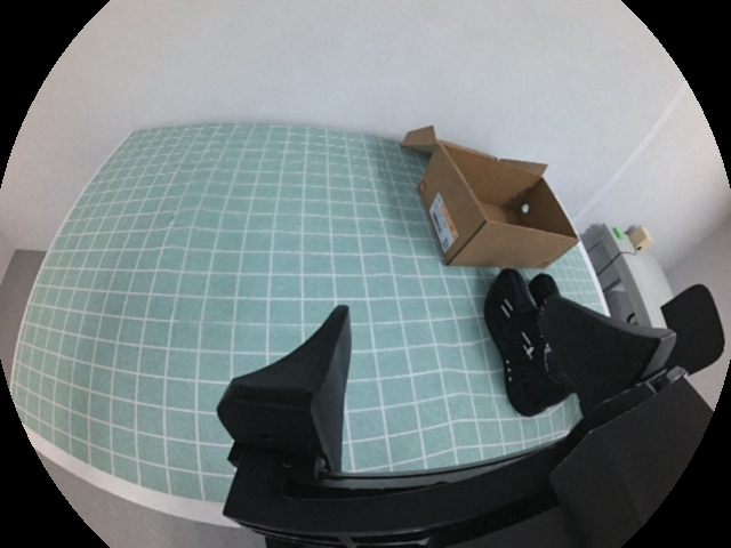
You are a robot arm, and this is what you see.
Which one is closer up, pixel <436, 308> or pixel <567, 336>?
pixel <567, 336>

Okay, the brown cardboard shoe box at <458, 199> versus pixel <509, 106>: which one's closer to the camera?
the brown cardboard shoe box at <458, 199>

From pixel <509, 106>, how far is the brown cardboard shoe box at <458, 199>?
476 mm

